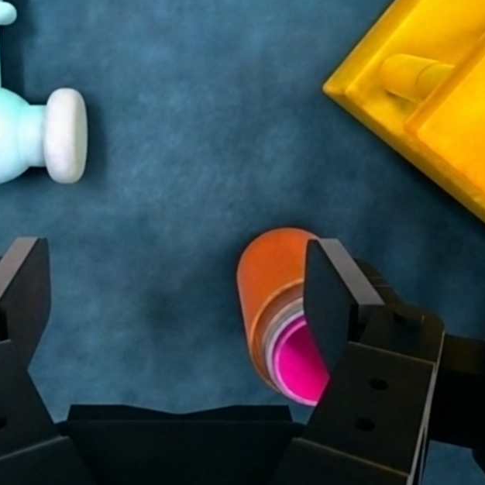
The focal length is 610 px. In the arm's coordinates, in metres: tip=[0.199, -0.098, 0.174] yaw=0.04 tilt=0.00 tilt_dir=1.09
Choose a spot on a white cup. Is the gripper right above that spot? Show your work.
White cup: pixel (292, 313)
Where the gripper would land: (176, 176)
Offset right in the image ≈ 0.037 m
Offset up in the image ≈ -0.027 m
Image right, in the arm's axes = (cos(yaw), sin(yaw)) = (cos(0.04), sin(0.04)) = (0.999, 0.040)
Image up, in the arm's axes = (-sin(yaw), cos(yaw)) = (-0.040, 0.999)
Move = offset right × image right + offset up × image up = 0.037 × (0.999, 0.040) + (-0.027) × (-0.040, 0.999) = (0.038, -0.025) m
Target = tip + move = (0.199, -0.098) + (0.038, -0.025) = (0.237, -0.123) m
Distance to move = √(0.038² + (-0.025)²) = 0.045 m
Lined up (within 0.02 m)? 0.045 ≥ 0.02, so no
